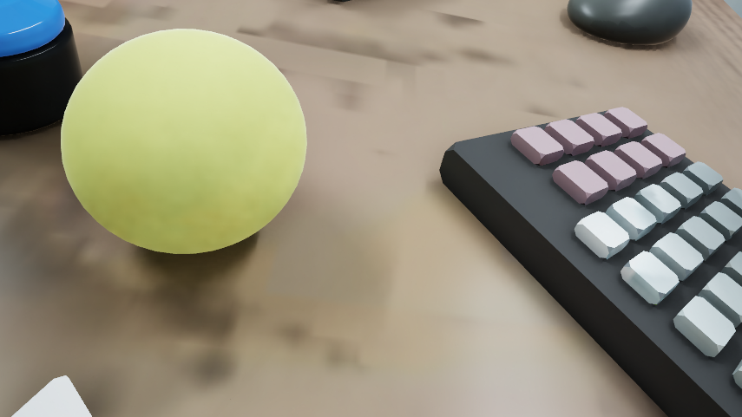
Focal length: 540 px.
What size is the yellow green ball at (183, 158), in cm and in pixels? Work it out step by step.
Physical size ≈ 6.1 cm
Endpoints: (183, 28), (183, 253)
Size in the image = 253 - 28 = 225 px
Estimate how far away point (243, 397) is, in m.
0.139
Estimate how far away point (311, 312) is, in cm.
16.3
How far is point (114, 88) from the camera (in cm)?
13.2
